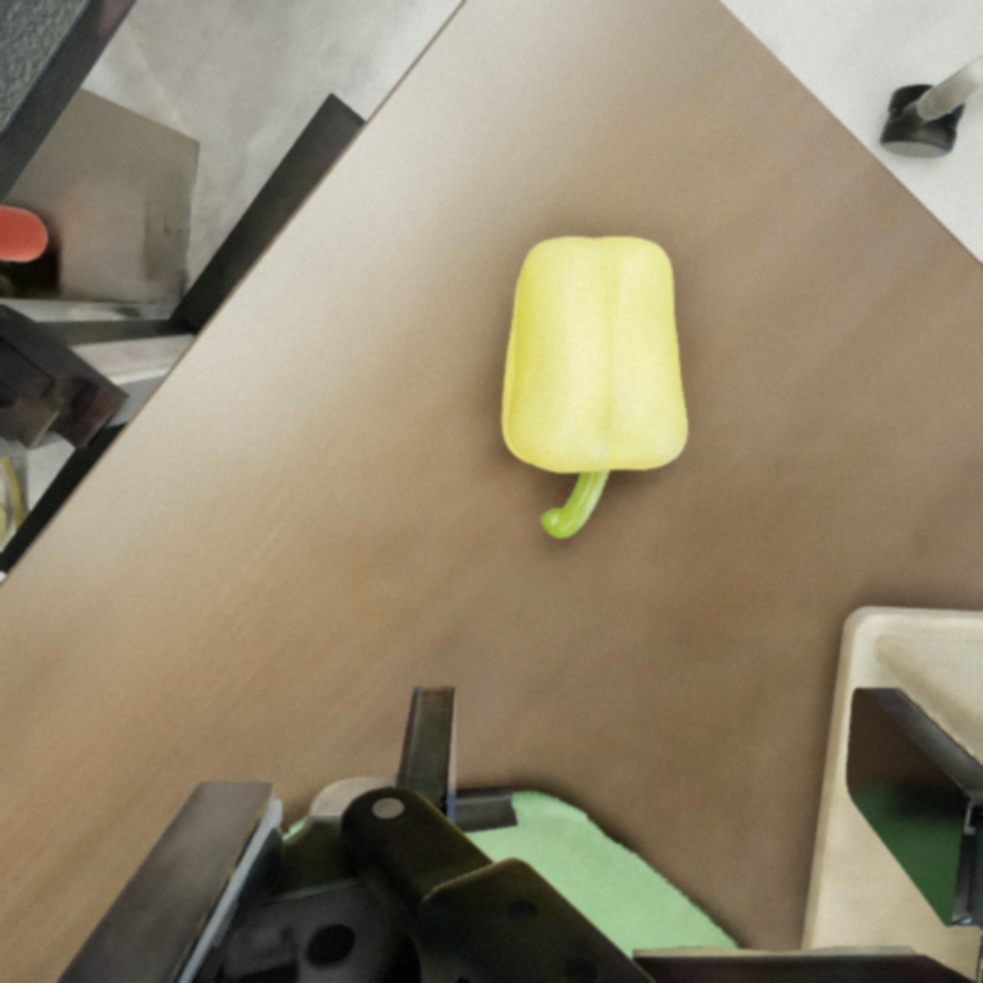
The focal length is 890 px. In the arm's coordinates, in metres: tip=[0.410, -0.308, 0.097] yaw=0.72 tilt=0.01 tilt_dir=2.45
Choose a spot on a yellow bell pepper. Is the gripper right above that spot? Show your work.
Yellow bell pepper: at (570, 390)
Where the gripper would land: (587, 565)
Error right in the picture ≈ -0.010 m
Error up in the picture ≈ 0.055 m
Picture right, in the arm's axes = (cos(yaw), sin(yaw)) = (cos(0.72), sin(0.72)) = (0.752, 0.659)
Picture up, in the arm's axes = (-sin(yaw), cos(yaw)) = (-0.659, 0.752)
Move = error right · picture right + error up · picture up = -0.010 · (0.752, 0.659) + 0.055 · (-0.659, 0.752) = (-0.044, 0.035) m
Goal = tip + move = (0.410, -0.308) + (-0.044, 0.035) = (0.366, -0.273) m
Length of the move = √((-0.044)² + 0.035²) = 0.056 m
Lined up (within 0.02 m)? 0.056 ≥ 0.02, so no
